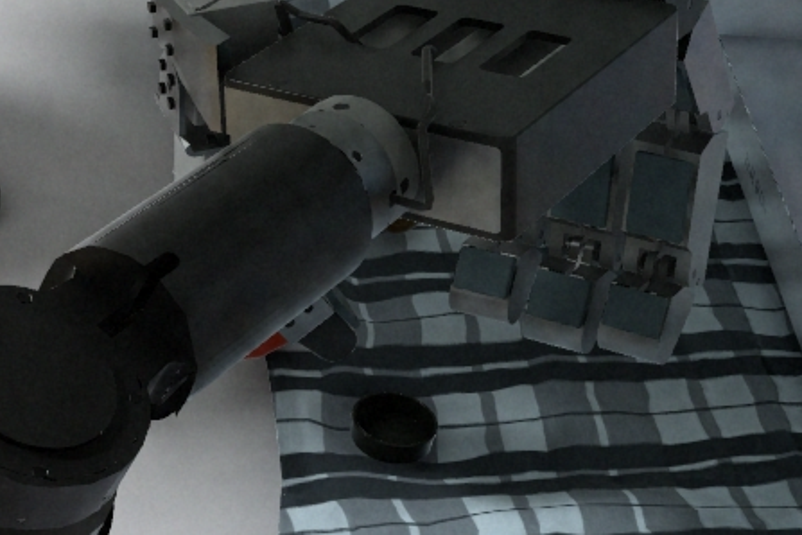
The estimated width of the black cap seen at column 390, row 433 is 3.4 cm.
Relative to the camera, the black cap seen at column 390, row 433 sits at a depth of 89.1 cm.
